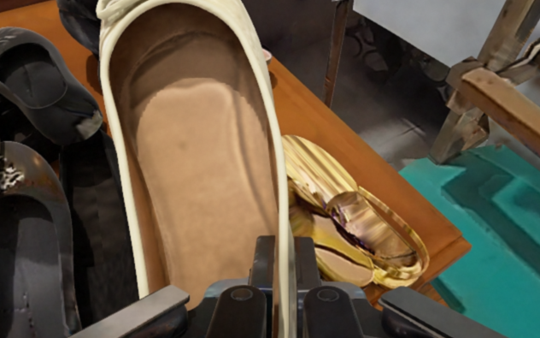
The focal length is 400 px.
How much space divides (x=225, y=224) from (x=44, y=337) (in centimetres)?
22.1

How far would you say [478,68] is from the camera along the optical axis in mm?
470

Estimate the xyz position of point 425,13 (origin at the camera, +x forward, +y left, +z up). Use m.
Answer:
(0.681, -0.266, 0.264)

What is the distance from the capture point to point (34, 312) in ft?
1.021

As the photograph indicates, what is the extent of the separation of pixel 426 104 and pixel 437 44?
108.4 centimetres

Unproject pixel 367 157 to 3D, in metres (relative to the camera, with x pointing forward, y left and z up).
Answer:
(0.501, -0.124, 0.014)

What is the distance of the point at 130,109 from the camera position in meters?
0.208

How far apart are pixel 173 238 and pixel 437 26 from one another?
2.162 ft

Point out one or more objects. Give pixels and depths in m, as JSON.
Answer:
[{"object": "black flat", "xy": [55, 113], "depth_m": 0.375}, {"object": "wooden rack", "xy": [490, 81], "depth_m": 0.458}]

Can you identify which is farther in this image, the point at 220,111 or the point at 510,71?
the point at 510,71

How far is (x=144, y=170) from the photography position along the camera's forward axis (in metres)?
0.195

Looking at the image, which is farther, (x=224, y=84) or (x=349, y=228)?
(x=349, y=228)

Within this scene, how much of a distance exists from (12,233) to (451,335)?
370mm

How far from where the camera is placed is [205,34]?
0.215m

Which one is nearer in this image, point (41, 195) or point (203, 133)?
point (203, 133)

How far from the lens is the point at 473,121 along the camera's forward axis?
0.623 metres

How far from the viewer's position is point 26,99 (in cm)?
44.4

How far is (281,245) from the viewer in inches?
5.20
